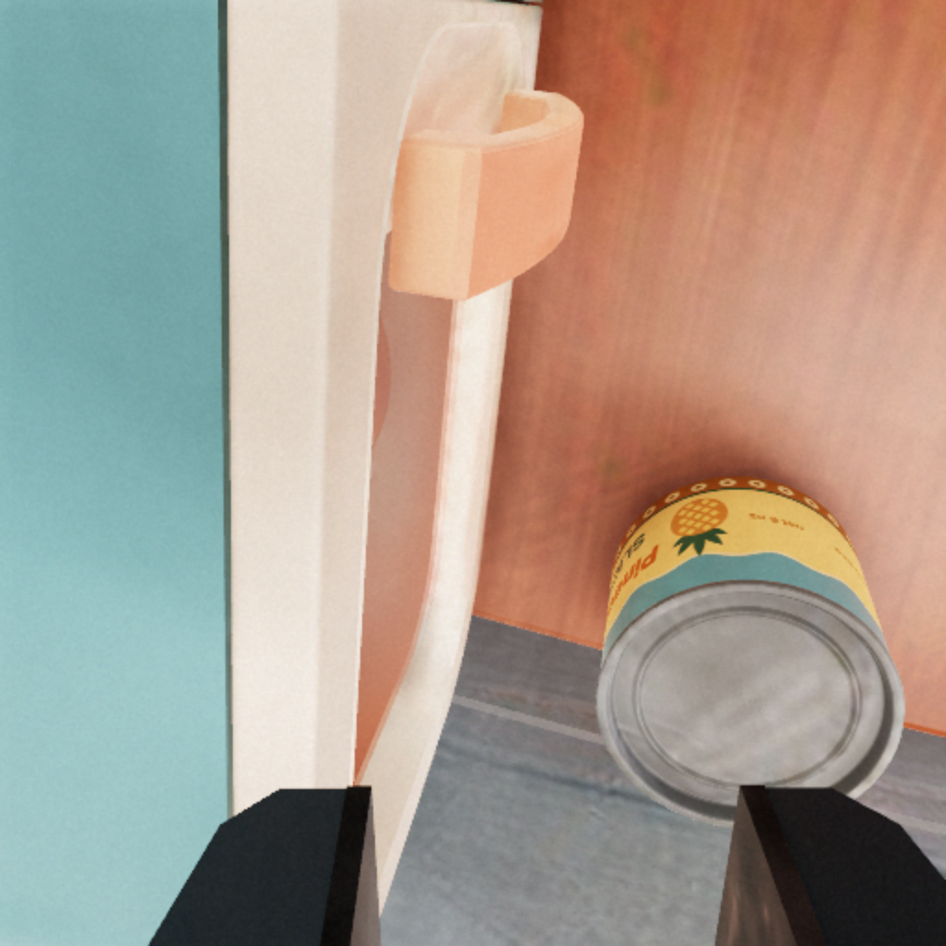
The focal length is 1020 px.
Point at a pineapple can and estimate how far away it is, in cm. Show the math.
Position in the image: (782, 686)
Opposite edges: (598, 680), (877, 617)
Size in the image = sqrt((877 - 598)^2 + (680 - 617)^2) = 286 px
True size ≈ 6.0 cm
Depth = focal length * true size / size in the image = 1020 * 6.0 / 286 = 21.4 cm
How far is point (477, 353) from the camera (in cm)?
23.0
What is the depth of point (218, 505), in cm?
10.9
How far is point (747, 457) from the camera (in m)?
0.256
